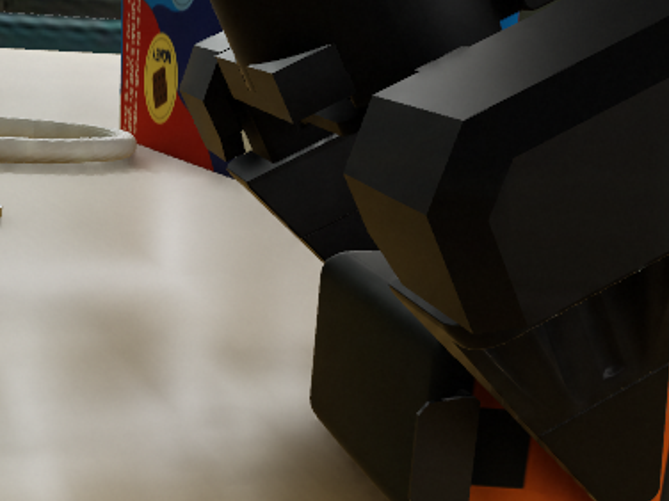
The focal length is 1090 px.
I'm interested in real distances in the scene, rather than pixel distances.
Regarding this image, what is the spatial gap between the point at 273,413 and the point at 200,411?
0.062 feet

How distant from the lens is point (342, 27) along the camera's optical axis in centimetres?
19.6

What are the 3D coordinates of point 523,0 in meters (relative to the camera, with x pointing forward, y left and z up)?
(0.202, -0.034, 0.045)

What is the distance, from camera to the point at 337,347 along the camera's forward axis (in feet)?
0.843

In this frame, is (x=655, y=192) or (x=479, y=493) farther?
(x=479, y=493)

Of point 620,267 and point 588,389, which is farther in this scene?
point 588,389

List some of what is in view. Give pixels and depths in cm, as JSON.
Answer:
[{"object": "white rope", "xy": [36, 146], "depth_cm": 65.5}]

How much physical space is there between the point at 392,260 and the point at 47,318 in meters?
0.208

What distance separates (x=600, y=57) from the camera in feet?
0.467

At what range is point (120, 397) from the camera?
28.4 cm

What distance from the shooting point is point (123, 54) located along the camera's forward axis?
81.7 cm

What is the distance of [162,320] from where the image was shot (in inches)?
14.07

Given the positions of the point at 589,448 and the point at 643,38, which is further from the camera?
the point at 589,448

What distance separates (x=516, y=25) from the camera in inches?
6.80

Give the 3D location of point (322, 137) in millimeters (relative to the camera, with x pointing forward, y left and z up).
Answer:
(282, 3, 29)

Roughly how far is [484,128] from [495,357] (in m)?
0.052

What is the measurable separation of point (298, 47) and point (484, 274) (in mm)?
76

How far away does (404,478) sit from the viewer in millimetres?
219
